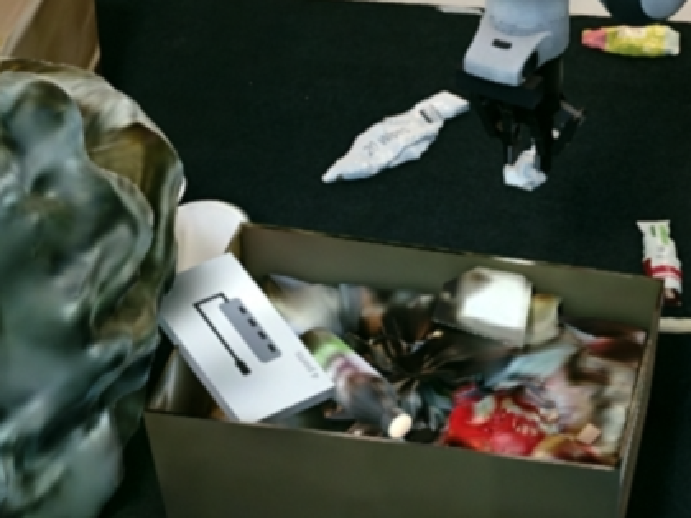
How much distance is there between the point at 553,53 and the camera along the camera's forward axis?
201.3cm

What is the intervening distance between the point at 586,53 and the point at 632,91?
11.0 centimetres

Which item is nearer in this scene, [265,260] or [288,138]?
[265,260]

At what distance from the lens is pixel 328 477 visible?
77.45 inches

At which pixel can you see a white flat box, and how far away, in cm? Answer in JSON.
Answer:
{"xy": [259, 387], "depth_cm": 200.5}

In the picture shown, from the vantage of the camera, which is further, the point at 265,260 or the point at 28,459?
the point at 265,260

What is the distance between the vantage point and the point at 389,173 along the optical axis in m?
2.559

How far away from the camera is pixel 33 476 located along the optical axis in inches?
79.50

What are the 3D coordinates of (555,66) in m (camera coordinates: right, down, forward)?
(0.221, -0.203, 2.037)

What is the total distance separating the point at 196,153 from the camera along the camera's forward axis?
2.611 metres

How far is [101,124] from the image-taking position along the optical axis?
200.7 centimetres

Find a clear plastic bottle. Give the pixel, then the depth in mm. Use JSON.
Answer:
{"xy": [371, 407], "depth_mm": 2001}

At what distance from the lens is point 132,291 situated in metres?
1.961

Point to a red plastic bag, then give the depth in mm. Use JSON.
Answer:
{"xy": [492, 425], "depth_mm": 2009}

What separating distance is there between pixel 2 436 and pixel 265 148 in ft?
2.598

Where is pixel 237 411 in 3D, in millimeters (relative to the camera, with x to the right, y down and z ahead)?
(-110, 157, 1979)

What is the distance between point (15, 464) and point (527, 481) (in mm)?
522

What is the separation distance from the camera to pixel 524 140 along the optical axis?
2600 millimetres

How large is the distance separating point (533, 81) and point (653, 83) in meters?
0.739

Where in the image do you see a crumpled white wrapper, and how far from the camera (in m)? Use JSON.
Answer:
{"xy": [390, 150], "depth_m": 2.572}

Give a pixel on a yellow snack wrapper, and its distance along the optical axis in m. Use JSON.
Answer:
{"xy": [667, 43], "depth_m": 2.742}
